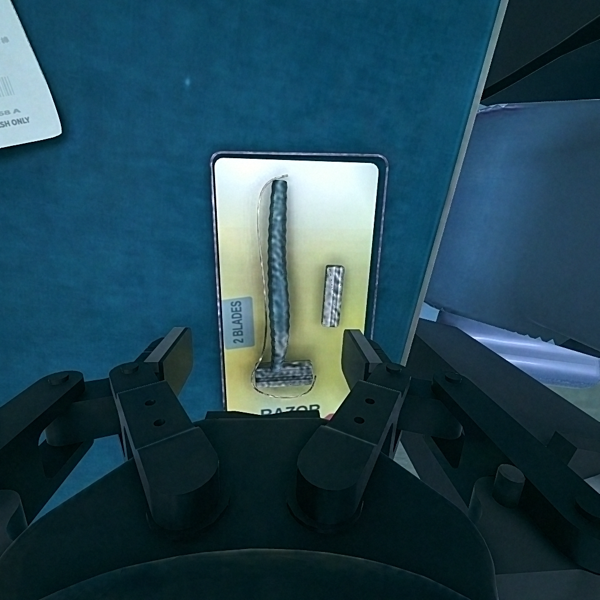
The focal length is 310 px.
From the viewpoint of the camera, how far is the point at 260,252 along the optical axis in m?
0.17

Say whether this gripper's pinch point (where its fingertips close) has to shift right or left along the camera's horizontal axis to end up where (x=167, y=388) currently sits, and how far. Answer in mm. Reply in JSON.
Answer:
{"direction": "left", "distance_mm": 20}

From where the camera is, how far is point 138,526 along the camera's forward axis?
0.05 m

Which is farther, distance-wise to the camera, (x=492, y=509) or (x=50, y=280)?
(x=50, y=280)

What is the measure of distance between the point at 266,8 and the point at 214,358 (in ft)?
0.65

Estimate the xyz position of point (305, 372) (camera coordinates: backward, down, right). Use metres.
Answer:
(-0.201, 0.046, 0.004)

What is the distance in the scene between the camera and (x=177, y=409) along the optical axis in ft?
0.25

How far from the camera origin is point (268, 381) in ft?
0.66

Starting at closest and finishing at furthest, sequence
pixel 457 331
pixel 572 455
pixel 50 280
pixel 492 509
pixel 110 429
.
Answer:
1. pixel 492 509
2. pixel 110 429
3. pixel 50 280
4. pixel 572 455
5. pixel 457 331

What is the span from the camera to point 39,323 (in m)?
0.20

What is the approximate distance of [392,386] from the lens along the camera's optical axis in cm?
9.9

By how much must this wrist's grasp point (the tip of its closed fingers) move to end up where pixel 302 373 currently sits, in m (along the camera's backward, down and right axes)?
(-0.048, 0.025, 0.017)

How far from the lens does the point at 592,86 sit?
381mm

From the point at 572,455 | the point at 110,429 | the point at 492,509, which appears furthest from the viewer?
the point at 572,455

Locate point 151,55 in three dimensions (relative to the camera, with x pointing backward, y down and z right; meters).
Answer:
(-0.162, -0.126, -0.077)

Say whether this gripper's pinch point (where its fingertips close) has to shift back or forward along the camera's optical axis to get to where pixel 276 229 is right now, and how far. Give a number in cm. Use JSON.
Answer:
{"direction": "forward", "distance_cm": 2.2}

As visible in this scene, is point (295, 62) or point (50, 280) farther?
point (50, 280)

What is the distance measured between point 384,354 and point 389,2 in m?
0.18

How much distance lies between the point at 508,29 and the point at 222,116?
1.638 ft

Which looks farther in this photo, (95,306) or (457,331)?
(457,331)

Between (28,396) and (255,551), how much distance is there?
92mm

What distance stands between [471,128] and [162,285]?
208mm

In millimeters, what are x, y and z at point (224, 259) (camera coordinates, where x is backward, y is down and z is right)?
(-188, -24, -45)

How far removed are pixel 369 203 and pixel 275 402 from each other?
145 millimetres

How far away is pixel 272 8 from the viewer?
16.0cm

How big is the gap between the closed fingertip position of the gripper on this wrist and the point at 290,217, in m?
0.08

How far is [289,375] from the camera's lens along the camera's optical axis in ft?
0.66
